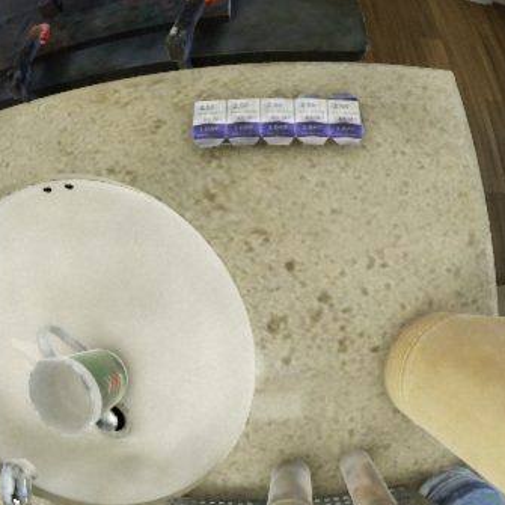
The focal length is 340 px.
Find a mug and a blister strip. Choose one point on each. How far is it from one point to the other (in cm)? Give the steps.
Mug: at (94, 382), depth: about 30.4 cm
Blister strip: at (270, 127), depth: about 27.8 cm
Offset in the image plane: about 30.6 cm
Depth offset = 30.4 - 27.8 = 2.6 cm
Distance = sqrt(offset in the image plane^2 + depth offset^2) = sqrt(30.6^2 + 2.6^2) = 30.7 cm
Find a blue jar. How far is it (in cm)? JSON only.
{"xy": [472, 502], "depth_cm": 18.5}
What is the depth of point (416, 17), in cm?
132.6
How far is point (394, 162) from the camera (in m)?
0.289
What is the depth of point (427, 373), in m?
0.180
